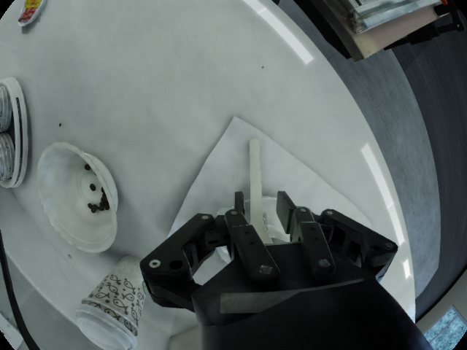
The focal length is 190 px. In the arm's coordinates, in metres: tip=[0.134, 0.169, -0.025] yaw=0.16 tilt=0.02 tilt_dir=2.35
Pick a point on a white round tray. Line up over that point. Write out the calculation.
White round tray: pixel (17, 137)
Where the gripper would land: (255, 189)
Gap right in the image ≈ -0.385 m
Gap up in the image ≈ 0.078 m
Image right, in the arm's axes = (cos(yaw), sin(yaw)) = (cos(0.16), sin(0.16)) = (0.987, 0.159)
Image up, in the arm's axes = (-sin(yaw), cos(yaw)) = (-0.159, 0.987)
Move = gap right * image right + gap up * image up = -0.385 * (0.987, 0.159) + 0.078 * (-0.159, 0.987) = (-0.392, 0.016) m
New position = tip + move = (0.134, 0.169) + (-0.392, 0.016) = (-0.258, 0.185) m
Length of the move = sqrt((-0.392)^2 + 0.016^2) = 0.392 m
Lined up before moving (within 0.02 m)? 0.392 >= 0.02, so no
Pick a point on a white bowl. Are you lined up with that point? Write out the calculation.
White bowl: pixel (61, 159)
Where the gripper would land: (255, 189)
Gap right in the image ≈ -0.261 m
Gap up in the image ≈ 0.034 m
Image right, in the arm's axes = (cos(yaw), sin(yaw)) = (cos(0.16), sin(0.16)) = (0.987, 0.159)
Image up, in the arm's axes = (-sin(yaw), cos(yaw)) = (-0.159, 0.987)
Move = gap right * image right + gap up * image up = -0.261 * (0.987, 0.159) + 0.034 * (-0.159, 0.987) = (-0.263, -0.008) m
New position = tip + move = (0.134, 0.169) + (-0.263, -0.008) = (-0.129, 0.161) m
Length of the move = sqrt((-0.263)^2 + (-0.008)^2) = 0.263 m
Lined up (within 0.02 m)? 0.263 >= 0.02, so no
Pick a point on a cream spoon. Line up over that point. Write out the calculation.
Cream spoon: pixel (257, 204)
Where the gripper would land: (255, 189)
Gap right in the image ≈ 0.003 m
Gap up in the image ≈ -0.013 m
Image right, in the arm's axes = (cos(yaw), sin(yaw)) = (cos(0.16), sin(0.16)) = (0.987, 0.159)
Image up, in the arm's axes = (-sin(yaw), cos(yaw)) = (-0.159, 0.987)
Move = gap right * image right + gap up * image up = 0.003 * (0.987, 0.159) + (-0.013) * (-0.159, 0.987) = (0.005, -0.012) m
New position = tip + move = (0.134, 0.169) + (0.005, -0.012) = (0.139, 0.157) m
Length of the move = sqrt(0.005^2 + (-0.012)^2) = 0.013 m
Lined up before moving (within 0.02 m)? 0.013 < 0.02, so yes
